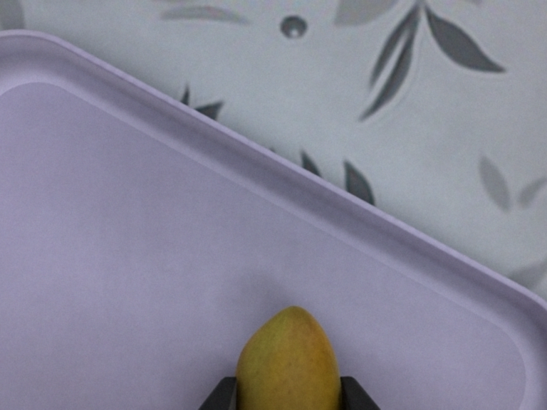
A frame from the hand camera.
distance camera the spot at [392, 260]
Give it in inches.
The camera is 6.1 inches from the spot at [392, 260].
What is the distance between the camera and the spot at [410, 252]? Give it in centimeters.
15.3 centimeters, roughly.
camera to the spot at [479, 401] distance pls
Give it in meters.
It's 0.148 meters away.
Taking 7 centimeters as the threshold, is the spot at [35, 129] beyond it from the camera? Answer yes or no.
Yes
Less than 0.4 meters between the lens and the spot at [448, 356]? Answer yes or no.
Yes
